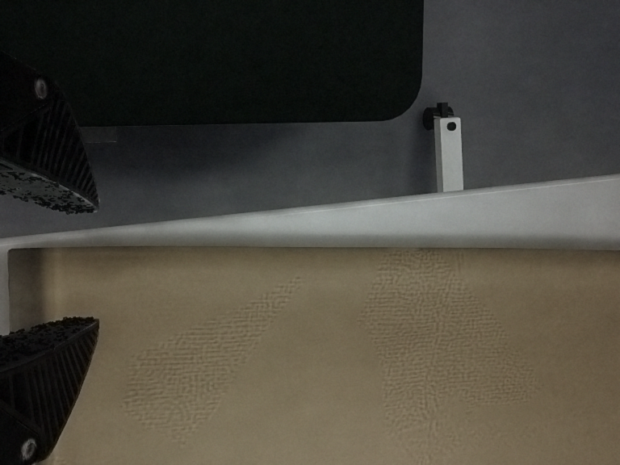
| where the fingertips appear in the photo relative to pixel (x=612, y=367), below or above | Above. |
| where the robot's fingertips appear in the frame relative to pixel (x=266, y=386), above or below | Above. |
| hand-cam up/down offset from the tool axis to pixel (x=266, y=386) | Down: 48 mm. |
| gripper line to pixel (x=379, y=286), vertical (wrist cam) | Down: 9 mm. |
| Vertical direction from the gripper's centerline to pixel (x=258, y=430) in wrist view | Down. |
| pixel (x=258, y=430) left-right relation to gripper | Right. |
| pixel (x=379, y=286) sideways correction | Right: 100 mm. |
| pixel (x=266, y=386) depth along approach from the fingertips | 44 mm. |
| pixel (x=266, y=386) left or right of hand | Right. |
